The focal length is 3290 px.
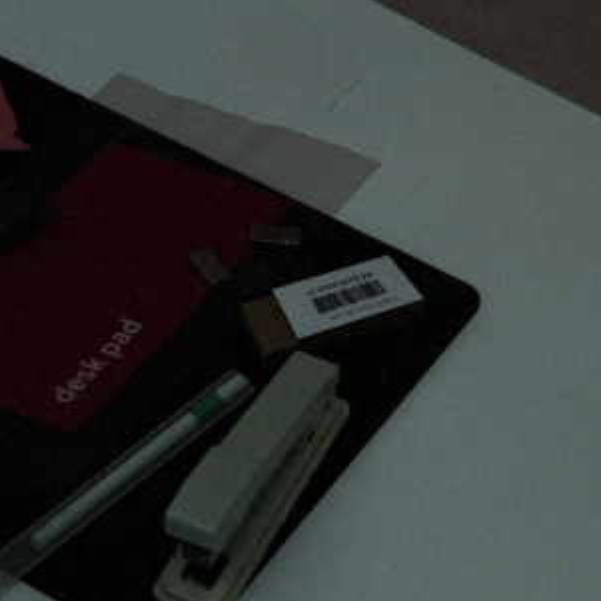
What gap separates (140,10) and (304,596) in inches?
16.96

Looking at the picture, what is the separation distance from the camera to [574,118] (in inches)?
73.09

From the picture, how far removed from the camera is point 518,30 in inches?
117.40

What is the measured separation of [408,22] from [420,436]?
0.31 metres

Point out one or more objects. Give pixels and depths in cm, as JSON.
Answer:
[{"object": "beige stapler", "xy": [252, 468], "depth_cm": 160.9}]

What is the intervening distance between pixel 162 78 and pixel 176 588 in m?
0.37

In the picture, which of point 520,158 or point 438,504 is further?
point 520,158

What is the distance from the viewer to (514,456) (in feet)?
5.56

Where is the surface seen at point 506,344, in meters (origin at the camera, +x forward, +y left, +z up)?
(1.745, -0.109, -0.023)

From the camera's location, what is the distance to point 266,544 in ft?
5.41

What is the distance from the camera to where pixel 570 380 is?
172.9cm

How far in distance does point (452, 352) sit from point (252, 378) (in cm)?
10.8

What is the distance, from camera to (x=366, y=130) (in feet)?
6.07

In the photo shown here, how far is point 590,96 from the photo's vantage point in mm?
2927

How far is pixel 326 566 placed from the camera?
1.65m

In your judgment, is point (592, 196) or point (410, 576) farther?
point (592, 196)

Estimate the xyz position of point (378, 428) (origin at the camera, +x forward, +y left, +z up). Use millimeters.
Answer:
(1703, -40, -66)

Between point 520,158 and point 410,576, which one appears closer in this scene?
point 410,576
